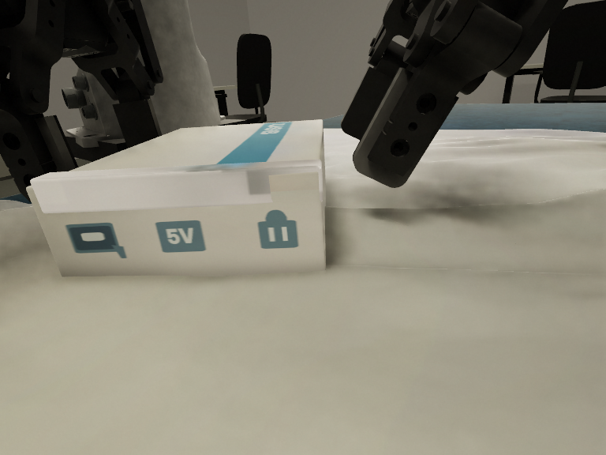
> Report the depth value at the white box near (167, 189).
10.7 centimetres.
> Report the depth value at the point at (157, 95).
35.4 centimetres.
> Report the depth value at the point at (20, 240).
16.6 centimetres.
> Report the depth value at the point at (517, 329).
8.9 centimetres.
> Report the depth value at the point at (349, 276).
11.1 centimetres.
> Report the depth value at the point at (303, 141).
14.9 centimetres.
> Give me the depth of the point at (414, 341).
8.8 centimetres.
